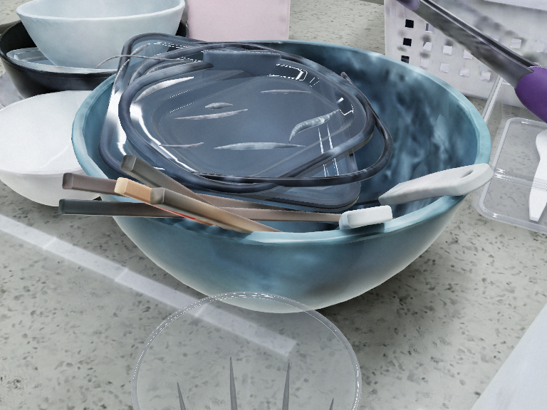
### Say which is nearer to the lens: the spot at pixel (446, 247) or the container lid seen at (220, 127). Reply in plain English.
Of the spot at pixel (446, 247) and the container lid seen at (220, 127), the lower depth value goes to the container lid seen at (220, 127).

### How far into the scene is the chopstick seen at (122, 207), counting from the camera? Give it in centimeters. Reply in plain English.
The z-distance from the camera to the chopstick seen at (122, 207) is 29.7 cm.

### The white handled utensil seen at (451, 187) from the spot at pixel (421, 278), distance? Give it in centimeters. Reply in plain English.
The straight-line distance between the white handled utensil seen at (451, 187) and the spot at pixel (421, 278) is 13.6 cm.

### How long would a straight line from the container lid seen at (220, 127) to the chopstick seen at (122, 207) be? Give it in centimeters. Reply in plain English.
The estimated distance from the chopstick seen at (122, 207) to the container lid seen at (220, 127) is 13.1 cm.

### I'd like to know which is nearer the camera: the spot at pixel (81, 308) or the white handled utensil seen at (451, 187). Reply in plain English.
Of the spot at pixel (81, 308) and the white handled utensil seen at (451, 187), the lower depth value goes to the white handled utensil seen at (451, 187).

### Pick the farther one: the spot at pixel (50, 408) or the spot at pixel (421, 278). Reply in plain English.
Of the spot at pixel (50, 408) and the spot at pixel (421, 278), the one with the larger depth is the spot at pixel (421, 278).

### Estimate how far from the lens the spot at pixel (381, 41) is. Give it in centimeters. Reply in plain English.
Looking through the camera, the spot at pixel (381, 41) is about 81.0 cm away.

